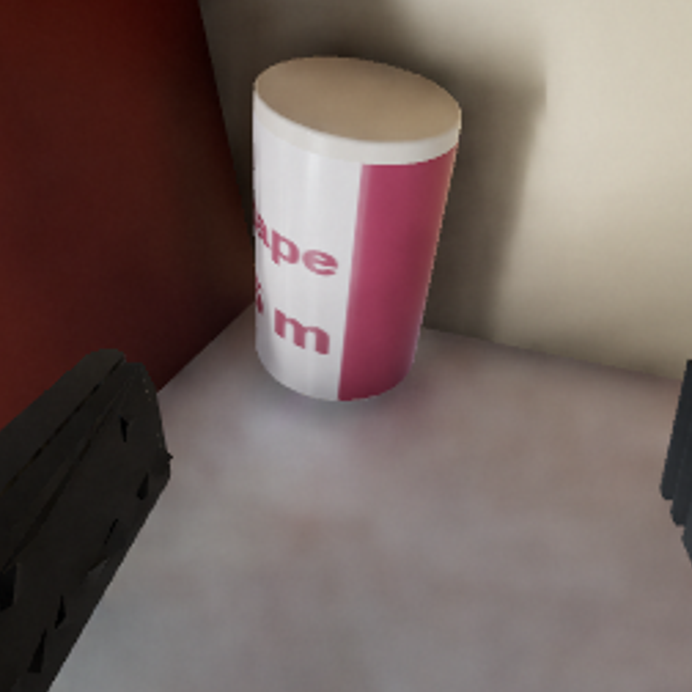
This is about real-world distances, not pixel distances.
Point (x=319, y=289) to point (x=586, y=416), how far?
Roughly 7 cm.

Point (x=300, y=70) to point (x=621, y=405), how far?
Roughly 10 cm.

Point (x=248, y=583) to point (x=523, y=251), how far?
Roughly 10 cm.

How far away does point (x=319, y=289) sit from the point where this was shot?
Roughly 14 cm.

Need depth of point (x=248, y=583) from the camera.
Roughly 12 cm.

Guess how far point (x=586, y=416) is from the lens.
Roughly 15 cm.

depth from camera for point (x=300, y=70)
Roughly 14 cm.

